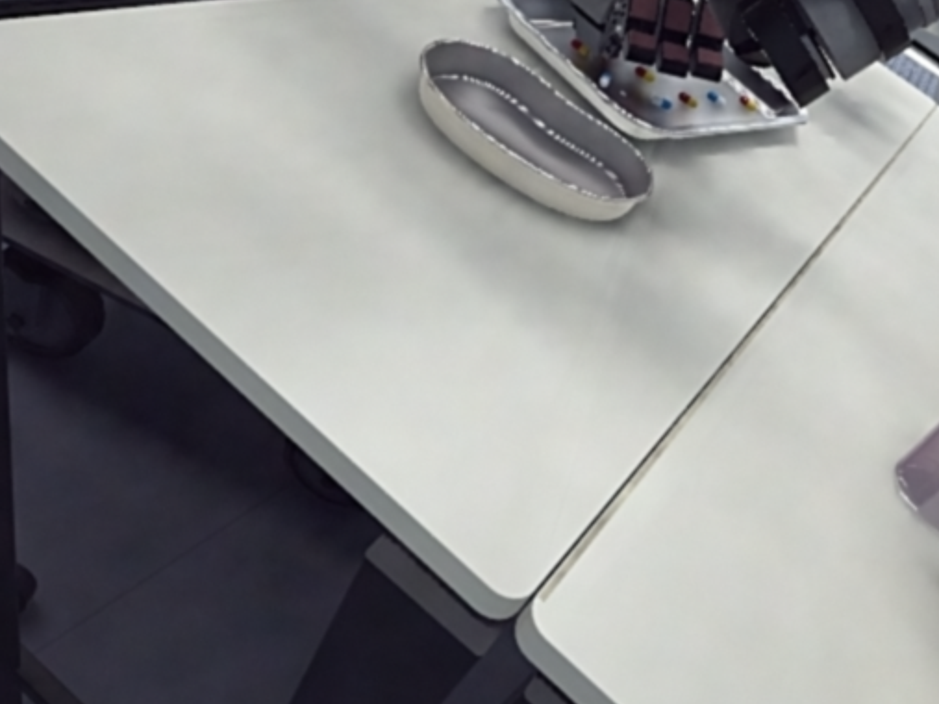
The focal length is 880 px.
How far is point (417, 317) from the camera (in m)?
0.42
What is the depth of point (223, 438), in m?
1.18
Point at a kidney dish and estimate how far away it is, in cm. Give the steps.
Position in the image: (488, 97)
Edge pixels: (420, 54), (629, 207)
Size in the image = √((629 − 420)² + (207 − 54)²) = 259 px
Actual size ≈ 16.9 cm
Distance = focal length × actual size / size in the image = 880 × 16.9 / 259 = 57.4 cm
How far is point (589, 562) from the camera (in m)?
0.36
